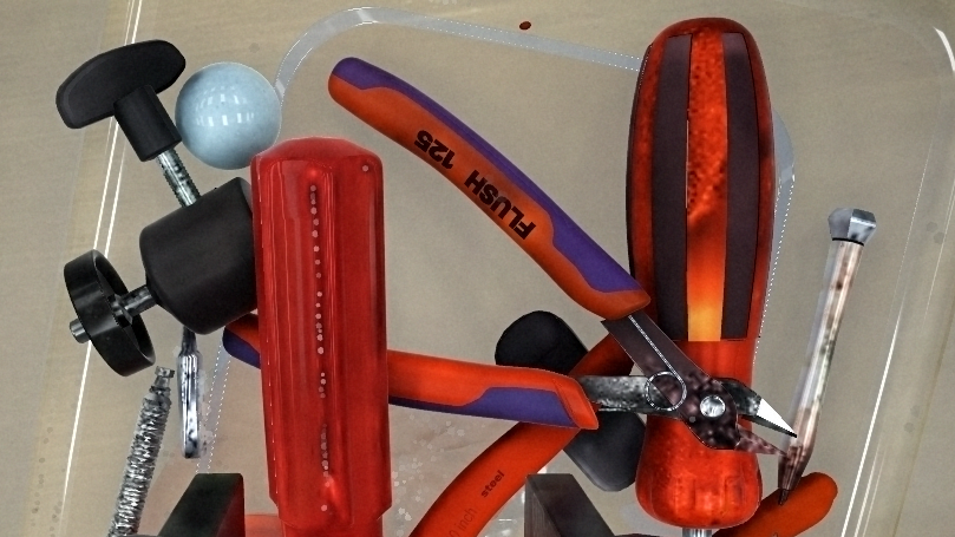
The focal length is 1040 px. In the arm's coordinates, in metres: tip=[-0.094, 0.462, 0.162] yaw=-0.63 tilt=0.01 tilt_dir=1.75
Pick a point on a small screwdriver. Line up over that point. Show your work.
Small screwdriver: at (857, 227)
Spot straight below the gripper: (385, 436)
Error right in the image: about 0.109 m
Error up in the image: about 0.045 m
Image right, in the arm's axes = (cos(yaw), sin(yaw)) = (cos(-0.63), sin(-0.63)) = (0.808, -0.589)
Image up, in the arm's axes = (-sin(yaw), cos(yaw)) = (0.589, 0.808)
Move = error right * image right + error up * image up = 0.109 * (0.808, -0.589) + 0.045 * (0.589, 0.808) = (0.115, -0.028) m
Goal = tip + move = (-0.094, 0.462) + (0.115, -0.028) = (0.021, 0.434) m
Length of the move = sqrt(0.115^2 + (-0.028)^2) = 0.118 m
Already lined up (within 0.02 m)? 0.118 >= 0.02, so no
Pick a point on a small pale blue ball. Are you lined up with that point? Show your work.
Small pale blue ball: at (207, 111)
Spot straight below the gripper: (385, 436)
Error right in the image: about -0.040 m
Error up in the image: about 0.070 m
Image right, in the arm's axes = (cos(yaw), sin(yaw)) = (cos(-0.63), sin(-0.63)) = (0.808, -0.589)
Image up, in the arm's axes = (-sin(yaw), cos(yaw)) = (0.589, 0.808)
Move = error right * image right + error up * image up = -0.040 * (0.808, -0.589) + 0.070 * (0.589, 0.808) = (0.009, 0.080) m
Goal = tip + move = (-0.094, 0.462) + (0.009, 0.080) = (-0.085, 0.542) m
Length of the move = sqrt(0.009^2 + 0.080^2) = 0.081 m
Lined up (within 0.02 m)? 0.081 >= 0.02, so no
